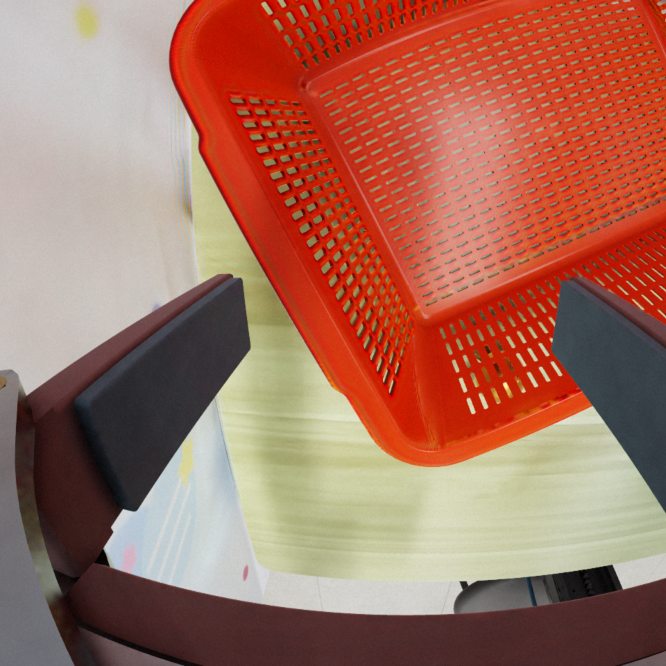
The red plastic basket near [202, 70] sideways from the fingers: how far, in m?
0.087 m left
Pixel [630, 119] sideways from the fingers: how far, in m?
0.175 m right
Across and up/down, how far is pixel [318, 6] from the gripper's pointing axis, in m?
0.055 m left, 0.160 m up
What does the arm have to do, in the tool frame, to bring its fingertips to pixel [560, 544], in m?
0.200 m right, 0.349 m down, 0.173 m forward
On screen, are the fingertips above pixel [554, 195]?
no
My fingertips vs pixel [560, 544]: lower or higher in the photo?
higher
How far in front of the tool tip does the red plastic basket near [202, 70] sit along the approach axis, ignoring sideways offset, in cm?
6.6 cm
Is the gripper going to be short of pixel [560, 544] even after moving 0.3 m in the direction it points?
no
